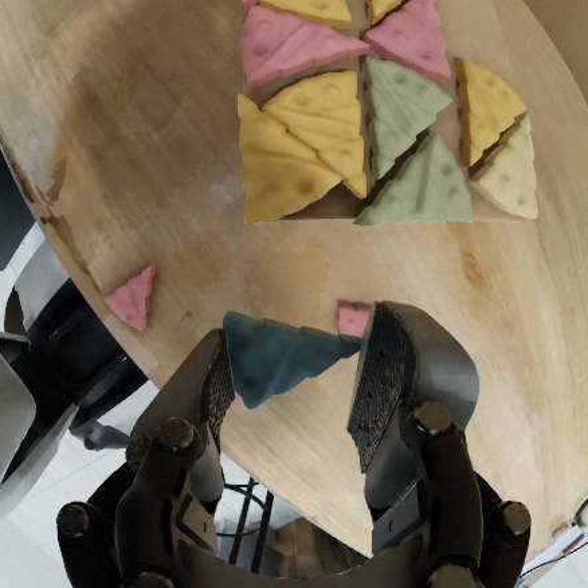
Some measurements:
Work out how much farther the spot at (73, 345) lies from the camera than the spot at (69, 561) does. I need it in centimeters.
59.2 centimeters
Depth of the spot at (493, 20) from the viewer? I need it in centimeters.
8.8 centimeters
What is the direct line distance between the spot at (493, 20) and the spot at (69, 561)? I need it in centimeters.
24.4 centimeters
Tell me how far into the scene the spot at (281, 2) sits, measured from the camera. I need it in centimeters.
8.3 centimeters
